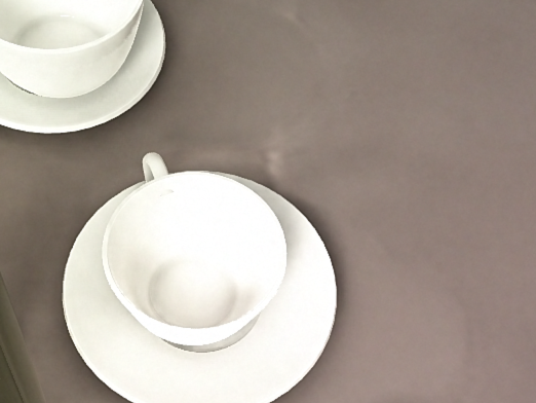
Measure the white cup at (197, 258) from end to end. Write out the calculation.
Real size ≈ 9.0 cm
Edge pixels: (112, 216), (273, 297)
Size in the image = sqrt((273 - 112)^2 + (297 - 216)^2) = 180 px
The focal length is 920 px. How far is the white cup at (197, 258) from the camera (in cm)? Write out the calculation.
Distance = focal length * real size / size in the image = 920 * 9.0 / 180 = 46.0 cm
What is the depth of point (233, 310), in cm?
49.2
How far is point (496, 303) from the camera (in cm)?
53.1
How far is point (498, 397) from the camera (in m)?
0.51
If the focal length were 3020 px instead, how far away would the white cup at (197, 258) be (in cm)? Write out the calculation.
Distance = focal length * real size / size in the image = 3020 * 9.0 / 180 = 151.0 cm
